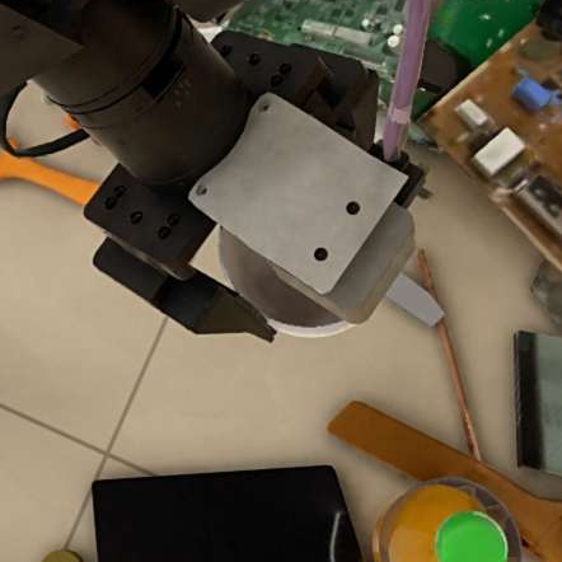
measured depth of the spot at pixel 272,434: 70cm
camera-to-black tablet at pixel 230,539 distance: 67cm
measured depth of the brown power board at pixel 555,109: 69cm
measured distance the black tablet at pixel 230,539 to the brown power board at pixel 555,109: 35cm
the spot at pixel 343,251 vs the spot at pixel 106,289 farther: The spot at pixel 106,289
the spot at pixel 106,383 depth value: 70cm
